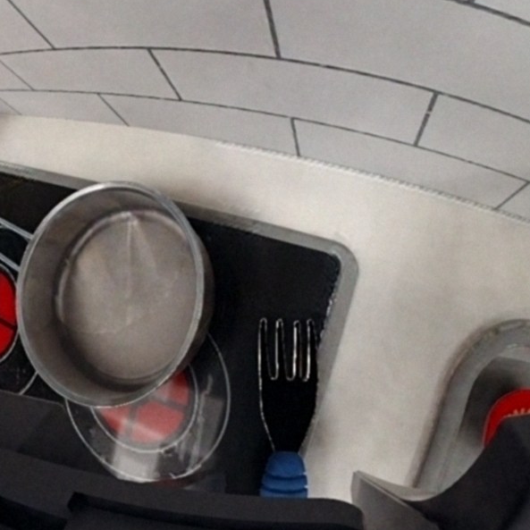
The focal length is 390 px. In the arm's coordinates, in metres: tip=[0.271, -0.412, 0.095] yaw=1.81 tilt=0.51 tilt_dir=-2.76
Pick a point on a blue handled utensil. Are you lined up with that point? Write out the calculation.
Blue handled utensil: pixel (285, 433)
Going straight down, the gripper lands at: (289, 475)
Gap right in the image ≈ -0.003 m
Gap up in the image ≈ 0.016 m
Image right, in the arm's axes = (cos(yaw), sin(yaw)) = (cos(1.81), sin(1.81)) = (-0.237, 0.972)
Image up, in the arm's axes = (-sin(yaw), cos(yaw)) = (-0.972, -0.237)
Move = gap right × image right + gap up × image up = -0.003 × (-0.237, 0.972) + 0.016 × (-0.972, -0.237) = (-0.015, -0.007) m
New position = tip + move = (0.271, -0.412) + (-0.015, -0.007) = (0.256, -0.419) m
Distance to move = √((-0.015)² + (-0.007)²) = 0.017 m
Lined up (within 0.02 m)? 0.017 < 0.02, so yes
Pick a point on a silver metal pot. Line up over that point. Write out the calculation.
Silver metal pot: pixel (139, 296)
Going straight down, the gripper lands at: (289, 475)
Gap right in the image ≈ -0.074 m
Gap up in the image ≈ 0.074 m
Image right, in the arm's axes = (cos(yaw), sin(yaw)) = (cos(1.81), sin(1.81)) = (-0.237, 0.972)
Image up, in the arm's axes = (-sin(yaw), cos(yaw)) = (-0.972, -0.237)
Move = gap right × image right + gap up × image up = -0.074 × (-0.237, 0.972) + 0.074 × (-0.972, -0.237) = (-0.054, -0.089) m
New position = tip + move = (0.271, -0.412) + (-0.054, -0.089) = (0.217, -0.501) m
Distance to move = √((-0.054)² + (-0.089)²) = 0.104 m
Lined up already (within 0.02 m)? 0.104 ≥ 0.02, so no
